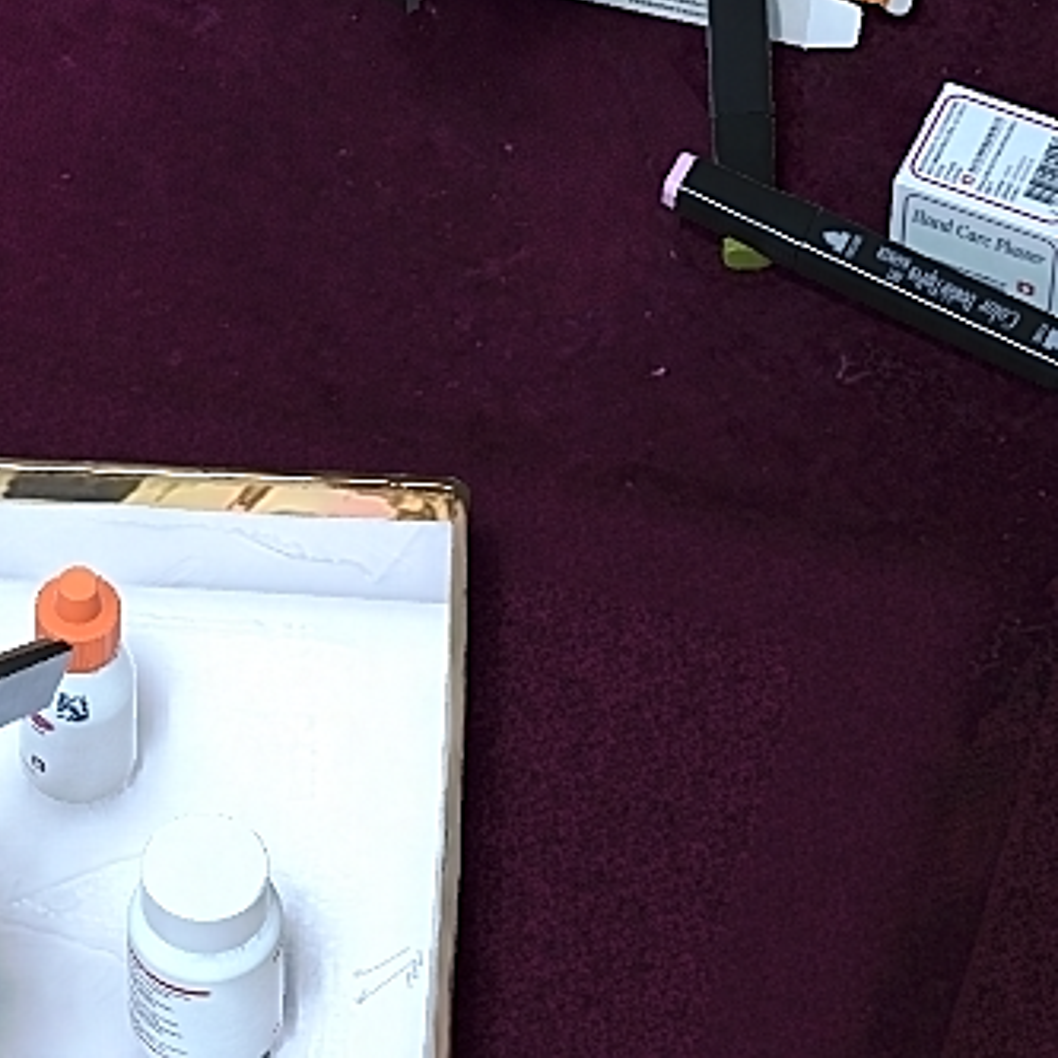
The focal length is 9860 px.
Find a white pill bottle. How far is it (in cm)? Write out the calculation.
Pixel: (179, 989)
Edge pixels: (127, 970), (281, 970)
Size in the image = 281 − 127 = 154 px
Actual size ≈ 3.5 cm
Depth = focal length × actual size / size in the image = 9860 × 3.5 / 154 = 224.1 cm
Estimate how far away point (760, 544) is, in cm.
237.2
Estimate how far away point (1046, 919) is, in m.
2.30
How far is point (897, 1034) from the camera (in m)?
2.28
